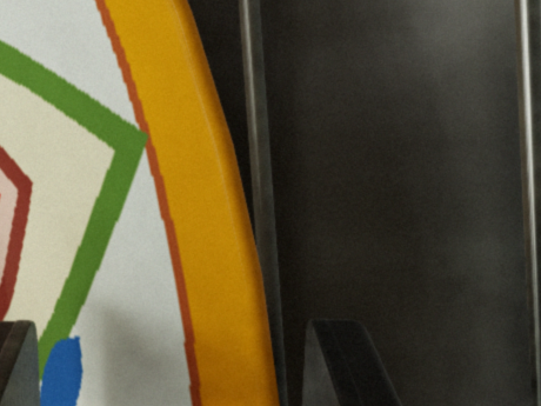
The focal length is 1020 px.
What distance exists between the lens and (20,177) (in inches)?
5.17

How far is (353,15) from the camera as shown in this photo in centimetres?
14.4

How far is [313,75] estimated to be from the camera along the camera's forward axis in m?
0.15

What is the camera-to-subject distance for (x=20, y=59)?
0.12m

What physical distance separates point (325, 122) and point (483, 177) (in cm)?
2.4

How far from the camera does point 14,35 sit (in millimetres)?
123

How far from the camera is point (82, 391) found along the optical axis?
0.423 feet

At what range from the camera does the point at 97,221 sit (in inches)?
4.68

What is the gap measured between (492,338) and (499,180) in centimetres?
2.2

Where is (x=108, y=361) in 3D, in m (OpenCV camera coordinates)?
(-0.020, 0.019, 0.123)

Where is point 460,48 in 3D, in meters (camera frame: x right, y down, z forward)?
(0.025, -0.020, 0.138)

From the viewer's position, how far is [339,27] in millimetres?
145

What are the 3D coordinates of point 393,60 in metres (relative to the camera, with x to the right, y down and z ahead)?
(0.017, -0.020, 0.142)

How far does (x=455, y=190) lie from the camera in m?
0.14

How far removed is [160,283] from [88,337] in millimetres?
20

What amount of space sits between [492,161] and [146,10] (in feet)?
0.19
